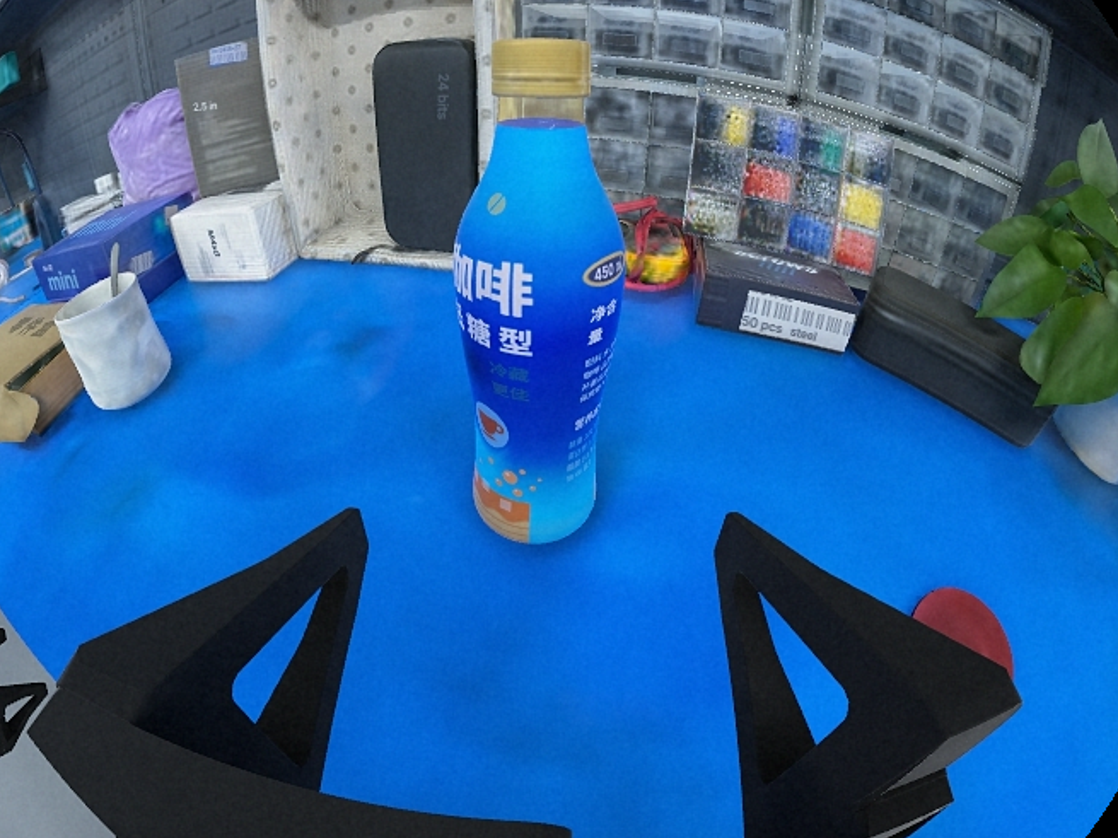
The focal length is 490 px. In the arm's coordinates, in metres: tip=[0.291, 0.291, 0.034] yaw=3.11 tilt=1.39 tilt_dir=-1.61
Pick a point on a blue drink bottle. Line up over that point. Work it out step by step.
Blue drink bottle: pixel (528, 449)
Where the gripper would land: (531, 676)
Offset right in the image ≈ -0.005 m
Offset up in the image ≈ 0.067 m
Image right, in the arm's axes = (cos(yaw), sin(yaw)) = (cos(3.11), sin(3.11)) = (-1.000, 0.032)
Image up, in the arm's axes = (-sin(yaw), cos(yaw)) = (-0.032, -1.000)
Move = offset right * image right + offset up * image up = -0.005 * (-1.000, 0.032) + 0.067 * (-0.032, -1.000) = (0.003, -0.067) m
New position = tip + move = (0.291, 0.291) + (0.003, -0.067) = (0.294, 0.224) m
Distance to move = sqrt(0.003^2 + (-0.067)^2) = 0.067 m
Lined up already (within 0.02 m)? 0.067 >= 0.02, so no
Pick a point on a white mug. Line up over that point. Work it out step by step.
White mug: pixel (96, 323)
Where the gripper would land: (531, 676)
Offset right in the image ≈ -0.327 m
Offset up in the image ≈ 0.163 m
Image right, in the arm's axes = (cos(yaw), sin(yaw)) = (cos(3.11), sin(3.11)) = (-1.000, 0.032)
Image up, in the arm's axes = (-sin(yaw), cos(yaw)) = (-0.032, -1.000)
Move = offset right * image right + offset up * image up = -0.327 * (-1.000, 0.032) + 0.163 * (-0.032, -1.000) = (0.322, -0.173) m
New position = tip + move = (0.291, 0.291) + (0.322, -0.173) = (0.613, 0.118) m
Distance to move = sqrt(0.322^2 + (-0.173)^2) = 0.366 m
Lined up already (within 0.02 m)? 0.366 >= 0.02, so no
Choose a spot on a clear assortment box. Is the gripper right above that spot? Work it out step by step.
Clear assortment box: pixel (787, 168)
Where the gripper would land: (531, 676)
Offset right in the image ≈ 0.213 m
Offset up in the image ≈ 0.344 m
Image right, in the arm's axes = (cos(yaw), sin(yaw)) = (cos(3.11), sin(3.11)) = (-1.000, 0.032)
Image up, in the arm's axes = (-sin(yaw), cos(yaw)) = (-0.032, -1.000)
Move = offset right * image right + offset up * image up = 0.213 * (-1.000, 0.032) + 0.344 * (-0.032, -1.000) = (-0.224, -0.337) m
New position = tip + move = (0.291, 0.291) + (-0.224, -0.337) = (0.067, -0.046) m
Distance to move = sqrt((-0.224)^2 + (-0.337)^2) = 0.405 m
Lined up (within 0.02 m)? 0.405 >= 0.02, so no
